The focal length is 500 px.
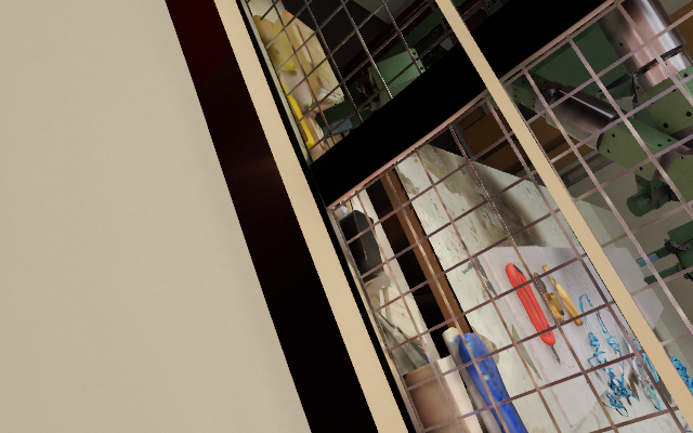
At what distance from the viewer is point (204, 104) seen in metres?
1.15

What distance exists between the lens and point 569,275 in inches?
49.98

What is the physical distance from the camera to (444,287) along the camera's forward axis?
2.517 ft

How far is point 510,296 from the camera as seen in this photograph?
0.90 metres

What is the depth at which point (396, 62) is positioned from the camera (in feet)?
2.31

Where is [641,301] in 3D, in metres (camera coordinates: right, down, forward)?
(1.075, 0.310, 1.829)

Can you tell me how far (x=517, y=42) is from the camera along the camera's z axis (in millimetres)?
541

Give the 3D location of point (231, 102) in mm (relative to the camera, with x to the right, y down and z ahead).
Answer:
(-252, -249, 1095)

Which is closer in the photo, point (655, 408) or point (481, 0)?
point (481, 0)

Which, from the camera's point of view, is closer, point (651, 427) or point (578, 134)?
point (578, 134)

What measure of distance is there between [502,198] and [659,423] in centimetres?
65.4

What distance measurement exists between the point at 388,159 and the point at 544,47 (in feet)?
0.71

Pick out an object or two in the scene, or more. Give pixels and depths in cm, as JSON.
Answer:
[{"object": "metal grille", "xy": [618, 323], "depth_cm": 47.5}]

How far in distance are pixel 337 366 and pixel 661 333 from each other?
149.5 centimetres

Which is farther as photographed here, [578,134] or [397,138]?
[578,134]

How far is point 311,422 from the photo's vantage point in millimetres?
903

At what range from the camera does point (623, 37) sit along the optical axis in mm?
603

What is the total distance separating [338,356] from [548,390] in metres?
0.35
